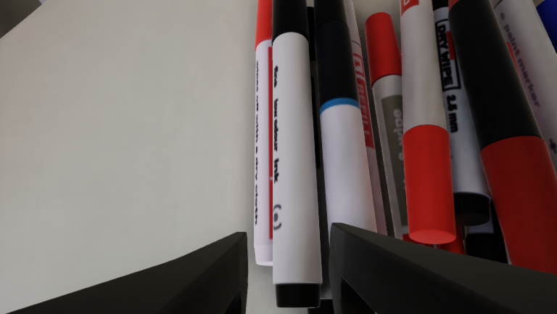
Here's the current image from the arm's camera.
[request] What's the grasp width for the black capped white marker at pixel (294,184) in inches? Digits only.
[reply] 0.6
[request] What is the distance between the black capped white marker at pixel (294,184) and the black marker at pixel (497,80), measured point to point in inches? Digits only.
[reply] 3.2
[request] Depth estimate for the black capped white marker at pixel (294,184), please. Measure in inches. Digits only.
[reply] 4.2
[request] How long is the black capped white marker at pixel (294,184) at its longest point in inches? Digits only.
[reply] 4.0
